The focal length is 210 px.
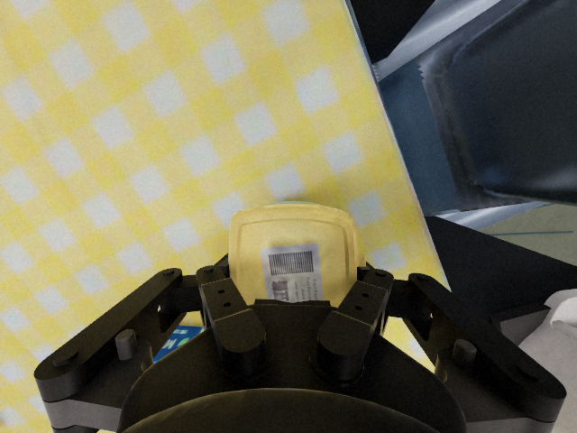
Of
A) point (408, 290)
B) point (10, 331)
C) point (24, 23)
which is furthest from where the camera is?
point (10, 331)

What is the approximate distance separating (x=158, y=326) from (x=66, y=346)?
0.029 meters

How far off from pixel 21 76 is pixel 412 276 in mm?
320

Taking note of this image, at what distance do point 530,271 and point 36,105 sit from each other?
1.759ft

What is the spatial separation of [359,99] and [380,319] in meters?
0.158

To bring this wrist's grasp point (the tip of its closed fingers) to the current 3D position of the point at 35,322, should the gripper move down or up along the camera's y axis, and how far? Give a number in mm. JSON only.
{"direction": "down", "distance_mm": 85}

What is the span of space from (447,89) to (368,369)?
0.364m

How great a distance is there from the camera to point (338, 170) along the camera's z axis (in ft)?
0.589

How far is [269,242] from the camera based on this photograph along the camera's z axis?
0.109m

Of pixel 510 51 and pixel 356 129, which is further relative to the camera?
pixel 510 51

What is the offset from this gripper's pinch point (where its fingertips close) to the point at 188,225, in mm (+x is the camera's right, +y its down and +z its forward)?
(-96, -21, 42)

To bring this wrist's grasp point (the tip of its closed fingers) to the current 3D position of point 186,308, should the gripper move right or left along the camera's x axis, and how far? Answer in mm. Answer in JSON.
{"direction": "left", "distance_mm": 54}

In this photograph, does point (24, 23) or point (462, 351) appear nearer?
point (462, 351)

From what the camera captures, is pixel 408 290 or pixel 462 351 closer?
pixel 462 351

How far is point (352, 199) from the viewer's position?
0.606 feet

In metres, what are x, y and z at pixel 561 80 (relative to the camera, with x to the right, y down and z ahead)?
(0.226, -0.113, 0.174)

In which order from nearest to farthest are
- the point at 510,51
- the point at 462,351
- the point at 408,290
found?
the point at 462,351 → the point at 408,290 → the point at 510,51

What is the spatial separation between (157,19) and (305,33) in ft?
0.368

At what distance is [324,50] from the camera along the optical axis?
0.523 feet

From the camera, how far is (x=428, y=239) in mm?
191

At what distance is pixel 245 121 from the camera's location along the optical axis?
0.173 m

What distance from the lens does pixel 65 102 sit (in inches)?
6.86

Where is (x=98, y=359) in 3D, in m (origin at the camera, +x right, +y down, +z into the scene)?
(-0.055, 0.042, 0.061)

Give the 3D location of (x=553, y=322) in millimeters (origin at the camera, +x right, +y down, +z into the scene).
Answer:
(242, 97, 192)

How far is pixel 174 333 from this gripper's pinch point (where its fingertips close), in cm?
15.6

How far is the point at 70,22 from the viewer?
0.527 feet

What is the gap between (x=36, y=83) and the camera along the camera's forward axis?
0.172 meters
